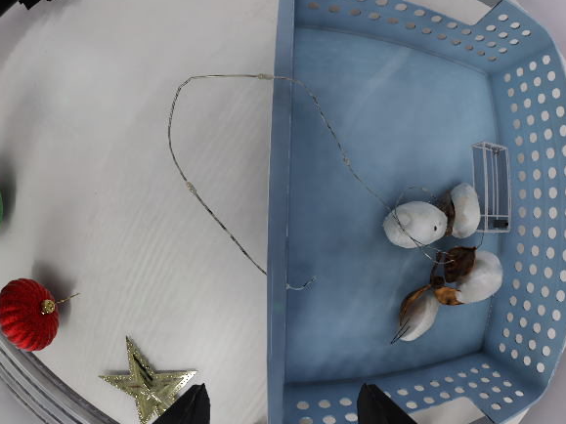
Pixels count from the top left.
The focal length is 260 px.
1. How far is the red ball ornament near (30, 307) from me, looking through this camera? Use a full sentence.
The camera is separated from the red ball ornament near (30, 307) by 11.3 cm.
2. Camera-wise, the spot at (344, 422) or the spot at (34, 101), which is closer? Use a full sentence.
Of the spot at (344, 422) and the spot at (34, 101), nearest the camera position is the spot at (344, 422).
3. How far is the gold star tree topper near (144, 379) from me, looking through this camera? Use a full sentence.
The z-distance from the camera to the gold star tree topper near (144, 379) is 15.1 cm.
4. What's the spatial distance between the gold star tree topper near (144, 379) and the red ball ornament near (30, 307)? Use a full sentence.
The real-world distance between the gold star tree topper near (144, 379) and the red ball ornament near (30, 307) is approximately 10.1 cm.
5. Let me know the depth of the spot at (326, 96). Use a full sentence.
In camera coordinates, the spot at (326, 96) has a depth of 16.2 cm.
